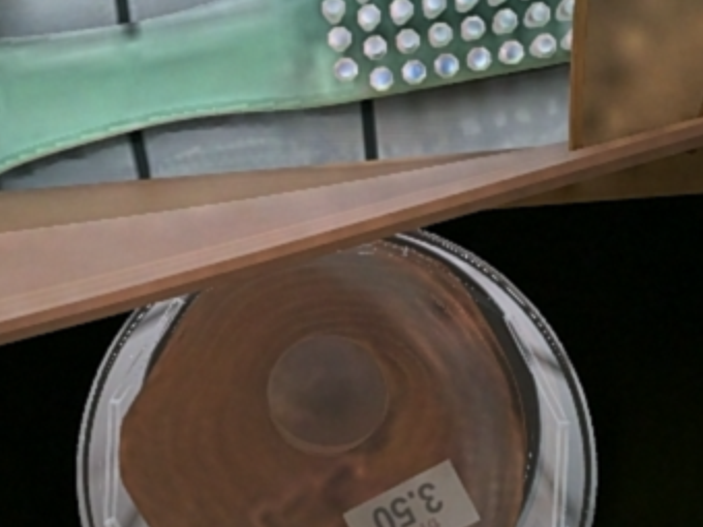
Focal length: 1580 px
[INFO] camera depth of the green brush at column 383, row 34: 323 millimetres
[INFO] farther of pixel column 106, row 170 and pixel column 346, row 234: pixel column 106, row 170
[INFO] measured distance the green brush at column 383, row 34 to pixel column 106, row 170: 64 millimetres
